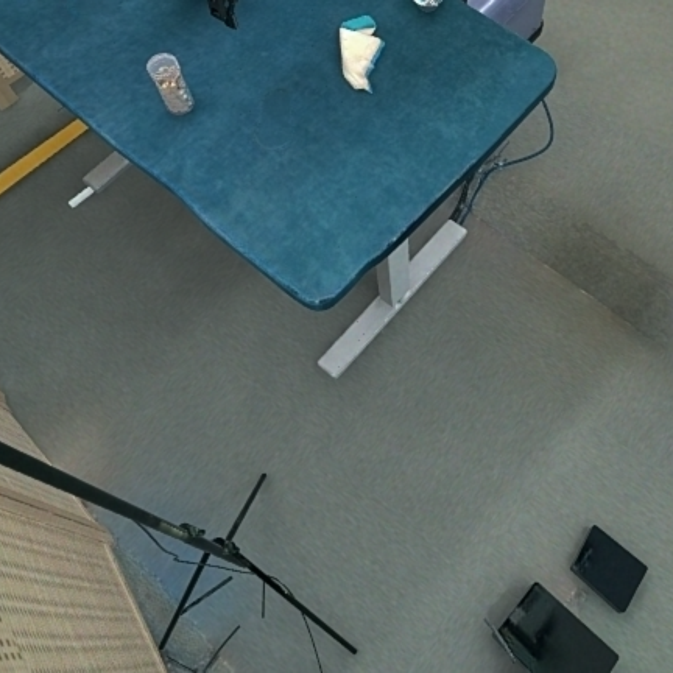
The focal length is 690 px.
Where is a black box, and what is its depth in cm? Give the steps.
Location: (614, 583)
Edge pixels: (591, 588), (624, 548)
Apparent span = √((624 - 591)² + (588 - 548)²) = 52 px
Real span ≈ 12.5 cm
Depth = focal length · real span / apparent span = 690 · 12.5 / 52 = 165.9 cm
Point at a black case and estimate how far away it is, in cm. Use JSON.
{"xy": [564, 642], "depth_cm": 151.9}
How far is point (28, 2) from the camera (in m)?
1.47
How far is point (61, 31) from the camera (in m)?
1.43
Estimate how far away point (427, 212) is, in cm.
122.7
